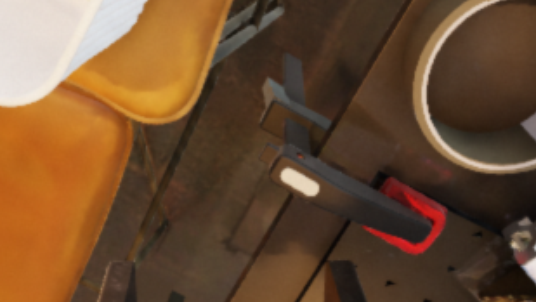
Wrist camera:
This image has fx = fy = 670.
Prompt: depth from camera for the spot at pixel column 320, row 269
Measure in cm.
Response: About 40.3 cm.

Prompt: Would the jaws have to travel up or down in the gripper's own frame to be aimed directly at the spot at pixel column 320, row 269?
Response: Down.

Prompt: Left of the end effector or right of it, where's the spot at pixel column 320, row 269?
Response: Right.

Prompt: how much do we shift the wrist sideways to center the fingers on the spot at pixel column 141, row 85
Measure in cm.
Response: Left: 4.8 cm.

